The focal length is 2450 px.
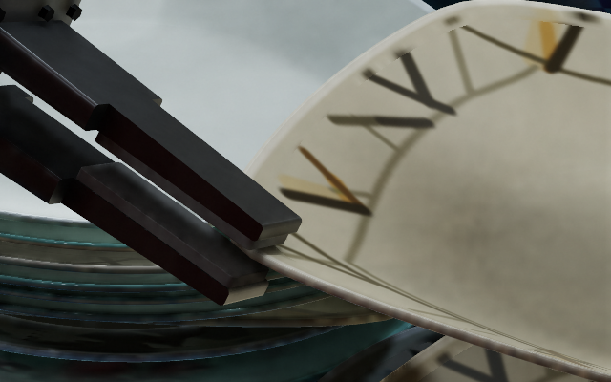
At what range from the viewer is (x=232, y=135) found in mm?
771

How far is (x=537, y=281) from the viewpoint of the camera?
0.612 m

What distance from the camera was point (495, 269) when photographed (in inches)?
24.22

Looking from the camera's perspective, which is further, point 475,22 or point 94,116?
point 475,22

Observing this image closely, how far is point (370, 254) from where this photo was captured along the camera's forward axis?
0.595 metres

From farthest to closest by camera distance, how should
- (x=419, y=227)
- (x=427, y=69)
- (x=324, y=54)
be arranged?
1. (x=324, y=54)
2. (x=427, y=69)
3. (x=419, y=227)

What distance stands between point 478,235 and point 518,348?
102mm

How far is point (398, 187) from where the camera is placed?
636mm

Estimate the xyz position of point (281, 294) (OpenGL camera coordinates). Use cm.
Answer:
(-0.7, -3.0, -70.6)

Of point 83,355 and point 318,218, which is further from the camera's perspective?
point 83,355

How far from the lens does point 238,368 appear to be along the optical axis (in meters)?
0.748

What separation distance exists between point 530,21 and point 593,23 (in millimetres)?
19

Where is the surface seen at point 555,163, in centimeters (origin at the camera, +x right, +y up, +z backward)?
(6.9, 0.8, -67.7)

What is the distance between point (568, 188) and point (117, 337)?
143 mm

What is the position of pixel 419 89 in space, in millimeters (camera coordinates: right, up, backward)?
(32, 28, -679)

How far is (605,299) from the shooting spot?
0.607 metres

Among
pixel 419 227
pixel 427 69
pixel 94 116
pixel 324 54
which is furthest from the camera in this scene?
pixel 324 54

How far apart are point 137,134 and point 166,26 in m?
0.282

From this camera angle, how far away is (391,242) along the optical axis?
0.608 metres

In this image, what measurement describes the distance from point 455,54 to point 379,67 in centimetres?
3.3

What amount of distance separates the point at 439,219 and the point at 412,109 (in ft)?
0.158

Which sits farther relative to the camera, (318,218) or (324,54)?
(324,54)

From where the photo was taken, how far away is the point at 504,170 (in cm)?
66.7
